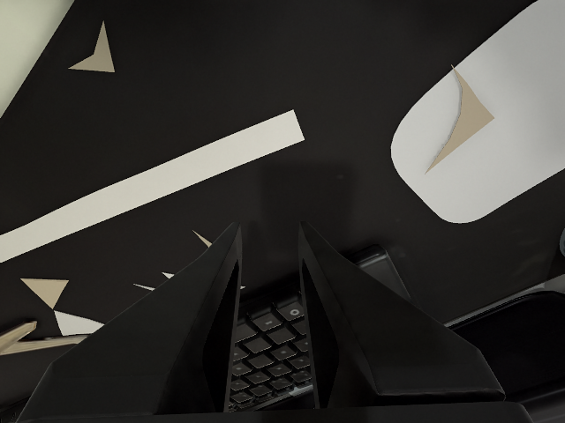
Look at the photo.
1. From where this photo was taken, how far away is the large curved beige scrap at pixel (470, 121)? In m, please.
It's about 0.125 m away.
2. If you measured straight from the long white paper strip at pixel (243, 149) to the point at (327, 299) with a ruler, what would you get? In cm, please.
My estimate is 8.0 cm.
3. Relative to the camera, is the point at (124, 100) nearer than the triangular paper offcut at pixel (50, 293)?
Yes
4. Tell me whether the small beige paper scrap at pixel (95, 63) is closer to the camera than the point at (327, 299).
No
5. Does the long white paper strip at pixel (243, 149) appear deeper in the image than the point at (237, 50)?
Yes
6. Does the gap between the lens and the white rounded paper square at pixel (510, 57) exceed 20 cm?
No
